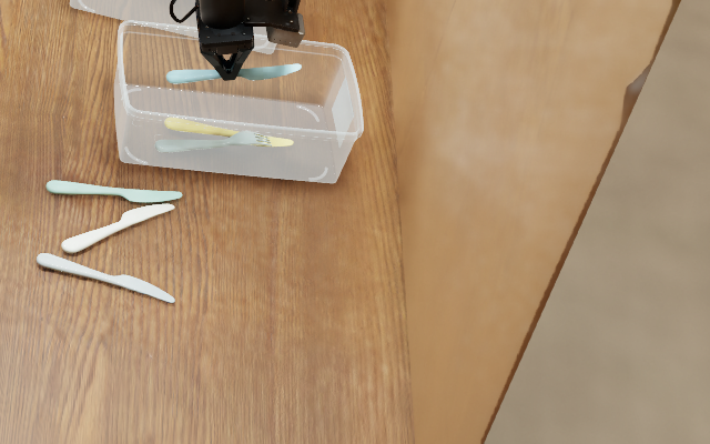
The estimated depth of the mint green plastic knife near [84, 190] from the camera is 9.0 ft.
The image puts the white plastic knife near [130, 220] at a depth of 8.9 ft.
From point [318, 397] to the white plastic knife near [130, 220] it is 1.1 ft.
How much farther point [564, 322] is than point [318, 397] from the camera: 4.4 ft.
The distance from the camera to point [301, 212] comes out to 9.2 ft.
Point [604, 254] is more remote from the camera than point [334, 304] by 4.5 ft.
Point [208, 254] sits 8.9 ft from the camera.
